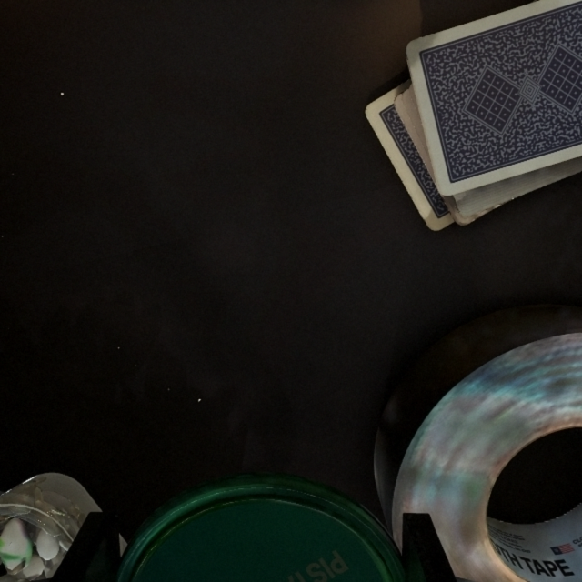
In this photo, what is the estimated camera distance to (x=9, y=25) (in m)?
0.247

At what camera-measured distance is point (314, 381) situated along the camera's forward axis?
28.2cm

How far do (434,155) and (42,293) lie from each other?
183 mm

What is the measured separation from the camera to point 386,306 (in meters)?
0.275

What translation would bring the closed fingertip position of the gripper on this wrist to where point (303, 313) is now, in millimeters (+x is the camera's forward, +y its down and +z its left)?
(94, -59, -14)

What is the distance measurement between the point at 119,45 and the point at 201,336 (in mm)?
131

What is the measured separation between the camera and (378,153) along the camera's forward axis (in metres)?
0.260

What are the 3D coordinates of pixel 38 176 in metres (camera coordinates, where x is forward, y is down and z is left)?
(0.260, -0.050, 0.111)

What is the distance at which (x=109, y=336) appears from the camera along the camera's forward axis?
0.275 metres

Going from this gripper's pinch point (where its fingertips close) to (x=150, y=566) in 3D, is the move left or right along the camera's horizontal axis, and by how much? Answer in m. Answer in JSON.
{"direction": "left", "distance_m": 0.031}

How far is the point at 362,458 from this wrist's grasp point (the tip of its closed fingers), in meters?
0.119

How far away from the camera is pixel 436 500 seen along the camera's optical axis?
0.801 feet

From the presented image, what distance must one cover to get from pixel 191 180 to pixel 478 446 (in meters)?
0.165

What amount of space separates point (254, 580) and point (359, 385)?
129 mm

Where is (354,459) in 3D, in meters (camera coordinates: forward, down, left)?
(0.290, 0.083, -0.031)

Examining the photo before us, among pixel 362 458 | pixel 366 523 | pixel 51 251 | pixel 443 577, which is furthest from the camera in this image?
pixel 362 458

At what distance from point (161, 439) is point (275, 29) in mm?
194

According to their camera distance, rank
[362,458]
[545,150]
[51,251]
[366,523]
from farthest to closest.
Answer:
[362,458] > [51,251] > [545,150] > [366,523]

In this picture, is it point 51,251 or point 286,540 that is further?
point 51,251

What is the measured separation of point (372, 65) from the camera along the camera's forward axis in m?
0.253

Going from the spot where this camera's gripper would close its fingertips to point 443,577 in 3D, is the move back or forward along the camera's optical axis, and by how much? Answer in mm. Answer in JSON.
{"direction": "back", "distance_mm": 42}

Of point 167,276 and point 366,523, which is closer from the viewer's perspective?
point 366,523

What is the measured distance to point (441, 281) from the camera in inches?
10.73

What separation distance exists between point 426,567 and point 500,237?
168 mm

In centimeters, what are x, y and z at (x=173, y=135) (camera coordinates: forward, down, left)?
(25.7, -6.8, 5.1)

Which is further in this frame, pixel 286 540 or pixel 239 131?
pixel 239 131

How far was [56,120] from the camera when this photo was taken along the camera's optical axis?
0.255m
